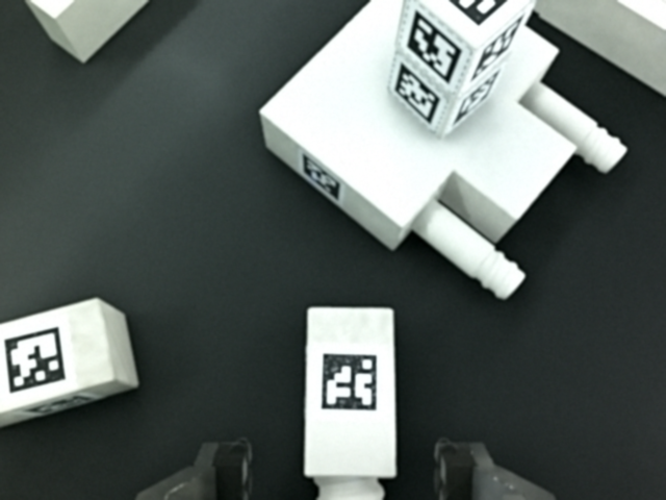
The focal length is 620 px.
Can you tell how far the white marker cube at 432,100 is from the camera?
Options: 17.0in | 8.6in
-> 8.6in
Can you tell how far the white rectangular block at 336,338 is from the camera?
Options: 5.4in | 8.5in
-> 8.5in
Can you tell how far the white pegged block at 342,120 is from the camera?
Options: 18.9in | 9.4in
-> 9.4in
Can you tell how far the spot at 218,335 is from the camera?
Options: 5.7in | 9.7in | 28.3in | 16.6in
-> 9.7in
Can you tell how far the spot at 211,51 is from the camera?
Options: 11.2in | 15.7in
-> 11.2in
Can you tell how far the spot at 234,297 is from the camera?
Options: 9.9in | 5.3in | 18.5in | 2.8in
-> 9.9in
what depth is the spot at 495,361 at
Options: 9.7in | 3.5in | 2.1in | 5.8in
-> 9.7in
What depth does the camera see the spot at 544,81 at?
Options: 5.1in | 11.1in
-> 11.1in
